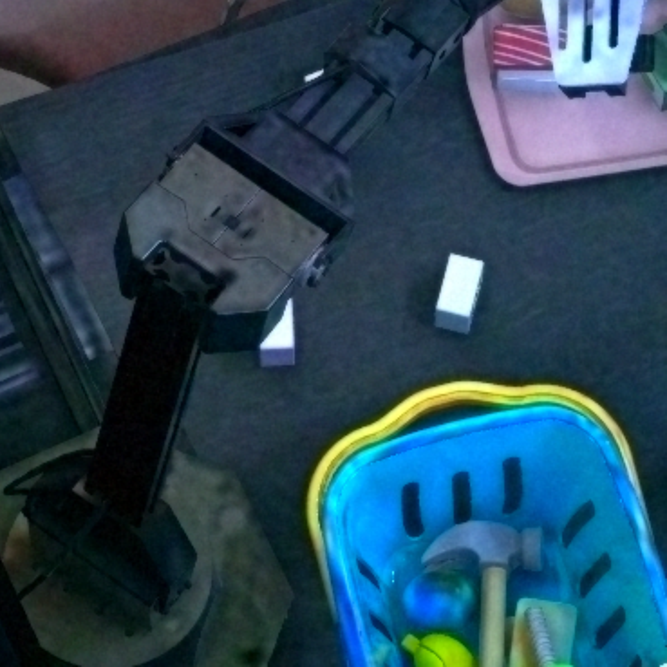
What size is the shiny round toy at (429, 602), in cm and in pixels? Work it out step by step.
Physical span ≈ 4.7 cm
Edge pixels: (401, 602), (480, 602)
Span in pixels = 480 − 401 = 79 px
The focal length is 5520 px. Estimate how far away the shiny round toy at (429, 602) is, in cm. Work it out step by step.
Depth = focal length × physical span / span in pixels = 5520 × 4.7 / 79 = 328.4 cm
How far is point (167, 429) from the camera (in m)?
3.034
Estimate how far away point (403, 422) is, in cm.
324.2
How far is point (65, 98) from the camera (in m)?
3.457
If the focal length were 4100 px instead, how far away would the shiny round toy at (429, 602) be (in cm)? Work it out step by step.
Depth = focal length × physical span / span in pixels = 4100 × 4.7 / 79 = 243.9 cm
